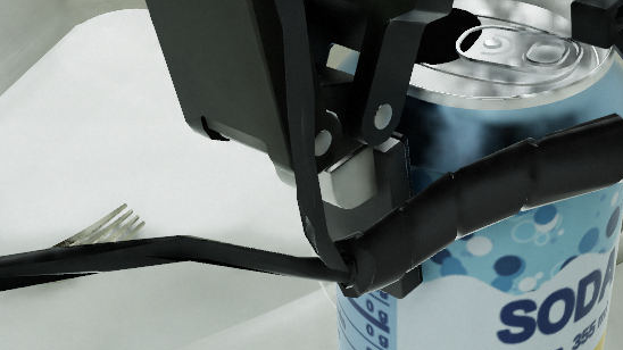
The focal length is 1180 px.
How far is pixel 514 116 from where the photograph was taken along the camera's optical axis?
0.737 feet

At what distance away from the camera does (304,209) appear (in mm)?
194

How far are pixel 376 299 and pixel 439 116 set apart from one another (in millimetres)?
49

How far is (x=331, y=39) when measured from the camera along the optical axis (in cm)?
22.7

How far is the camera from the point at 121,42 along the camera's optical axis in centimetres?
64.6

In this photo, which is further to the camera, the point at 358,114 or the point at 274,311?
the point at 274,311

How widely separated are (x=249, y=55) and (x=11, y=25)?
0.47 metres

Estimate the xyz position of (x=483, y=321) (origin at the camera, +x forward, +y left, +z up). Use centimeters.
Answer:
(24.6, -3.6, -3.1)

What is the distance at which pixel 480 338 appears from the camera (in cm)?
24.9

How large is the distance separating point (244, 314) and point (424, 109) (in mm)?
262

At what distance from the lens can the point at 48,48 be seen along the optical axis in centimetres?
64.1

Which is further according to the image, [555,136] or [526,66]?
[526,66]

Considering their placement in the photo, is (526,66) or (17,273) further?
(526,66)

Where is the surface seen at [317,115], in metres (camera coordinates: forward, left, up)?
(0.197, -0.001, 0.010)

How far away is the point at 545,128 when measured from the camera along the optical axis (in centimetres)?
22.6

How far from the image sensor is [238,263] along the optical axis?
0.20 metres

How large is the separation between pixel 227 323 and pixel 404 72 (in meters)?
0.27
